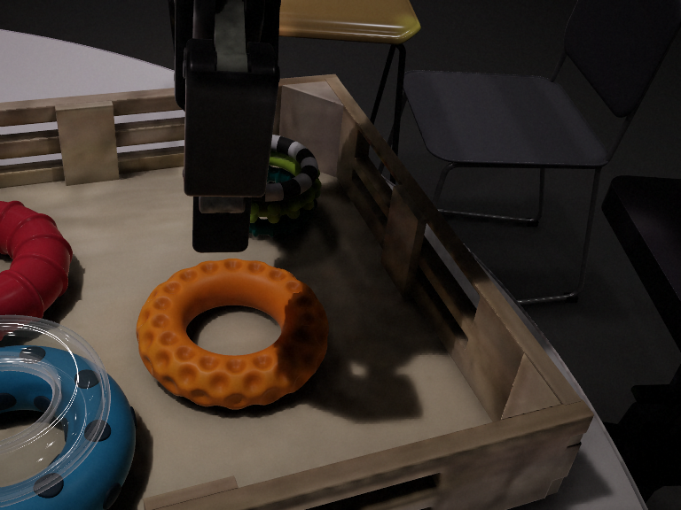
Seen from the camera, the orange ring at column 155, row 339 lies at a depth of 36 centimeters.
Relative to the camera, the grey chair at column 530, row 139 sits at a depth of 187 centimeters.
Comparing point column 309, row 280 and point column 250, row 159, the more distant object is point column 309, row 280.
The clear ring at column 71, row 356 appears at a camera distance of 31 centimeters.
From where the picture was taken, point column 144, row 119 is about 54 centimeters away.
